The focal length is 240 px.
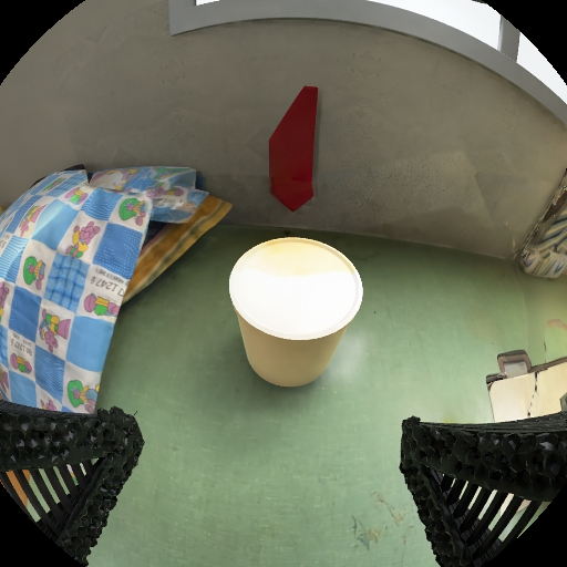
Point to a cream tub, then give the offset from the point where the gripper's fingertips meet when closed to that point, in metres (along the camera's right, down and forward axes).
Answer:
(269, 292), offset (-0.002, -0.048, 0.079)

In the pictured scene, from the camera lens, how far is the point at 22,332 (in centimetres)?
11.6

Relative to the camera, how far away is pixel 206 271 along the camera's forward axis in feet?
0.92

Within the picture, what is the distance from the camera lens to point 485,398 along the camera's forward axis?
17.2 cm

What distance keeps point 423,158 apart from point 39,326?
44.4 centimetres

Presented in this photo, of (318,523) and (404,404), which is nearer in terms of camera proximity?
(318,523)

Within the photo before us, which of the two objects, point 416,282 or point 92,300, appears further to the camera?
point 416,282

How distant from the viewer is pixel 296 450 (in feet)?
0.52

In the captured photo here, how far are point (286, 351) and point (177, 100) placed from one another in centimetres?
29.3

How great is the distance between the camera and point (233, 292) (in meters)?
0.14

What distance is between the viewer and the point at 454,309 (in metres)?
0.25

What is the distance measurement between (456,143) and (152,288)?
42.4cm

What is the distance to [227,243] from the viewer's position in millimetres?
317

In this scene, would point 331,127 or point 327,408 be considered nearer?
point 327,408

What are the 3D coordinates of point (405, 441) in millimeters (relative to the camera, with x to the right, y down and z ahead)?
(40, 51, 58)

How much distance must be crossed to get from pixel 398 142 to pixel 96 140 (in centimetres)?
41.2

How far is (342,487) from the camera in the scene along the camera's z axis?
13.5 centimetres

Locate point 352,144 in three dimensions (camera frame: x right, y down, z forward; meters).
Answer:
(0.081, -0.164, 0.240)
